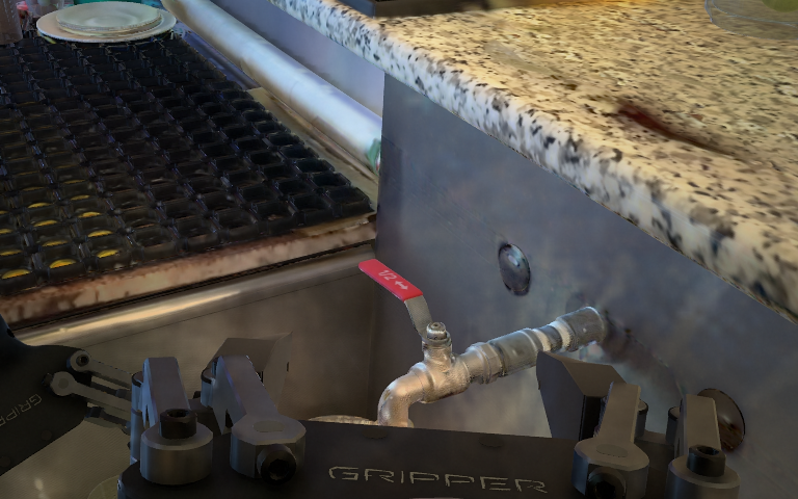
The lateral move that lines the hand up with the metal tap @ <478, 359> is 4.8 centimetres right.
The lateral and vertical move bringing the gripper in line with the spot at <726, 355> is 19.0 centimetres right and 7.5 centimetres down.
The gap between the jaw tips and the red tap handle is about 27.1 centimetres.
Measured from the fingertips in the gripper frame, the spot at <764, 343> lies 20.1 centimetres right, 6.2 centimetres down and 20.8 centimetres forward.
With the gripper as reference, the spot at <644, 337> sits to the right.
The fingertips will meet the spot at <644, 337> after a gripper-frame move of 15.9 centimetres right, 8.0 centimetres down and 28.6 centimetres forward.
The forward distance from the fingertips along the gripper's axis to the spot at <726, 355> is 23.0 centimetres.
